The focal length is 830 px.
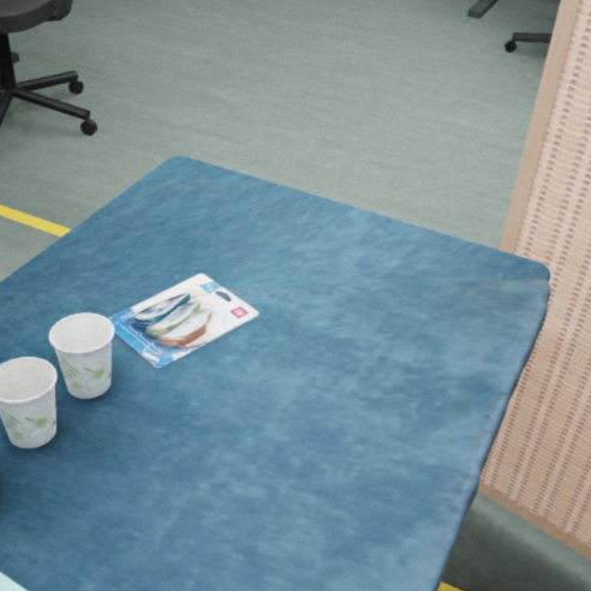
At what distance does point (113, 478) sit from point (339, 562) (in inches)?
10.25

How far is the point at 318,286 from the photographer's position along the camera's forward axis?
3.902 ft

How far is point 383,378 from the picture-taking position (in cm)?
104.1

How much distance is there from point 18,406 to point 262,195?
62.5 cm

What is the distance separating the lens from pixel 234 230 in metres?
1.295

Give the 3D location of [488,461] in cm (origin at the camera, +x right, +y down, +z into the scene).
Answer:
(40.8, 35.2, 173.7)

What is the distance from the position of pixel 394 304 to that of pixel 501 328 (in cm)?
15.1

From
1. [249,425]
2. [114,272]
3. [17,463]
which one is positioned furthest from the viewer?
[114,272]

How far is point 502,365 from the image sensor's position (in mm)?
1071

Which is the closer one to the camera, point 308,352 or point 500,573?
point 308,352

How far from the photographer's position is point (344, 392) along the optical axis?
1019 millimetres

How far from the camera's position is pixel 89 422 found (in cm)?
96.2

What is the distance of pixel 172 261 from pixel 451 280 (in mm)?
410

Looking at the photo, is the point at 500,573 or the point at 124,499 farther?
the point at 500,573

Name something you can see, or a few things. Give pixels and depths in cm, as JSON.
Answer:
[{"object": "paper cup", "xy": [83, 352], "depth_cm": 93.3}]

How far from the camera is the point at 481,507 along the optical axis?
1.821 m

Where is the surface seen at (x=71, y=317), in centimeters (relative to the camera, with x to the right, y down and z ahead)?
(-26.2, 2.6, 98.4)

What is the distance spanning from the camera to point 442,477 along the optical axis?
0.918 m
